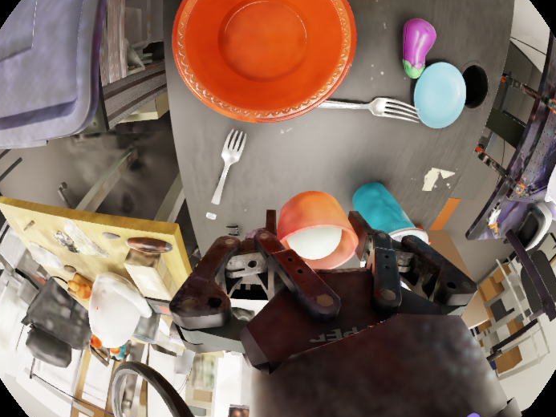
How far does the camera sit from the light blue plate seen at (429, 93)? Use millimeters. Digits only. 229
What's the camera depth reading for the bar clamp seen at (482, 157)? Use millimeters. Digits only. 361
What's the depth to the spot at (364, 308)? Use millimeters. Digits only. 76
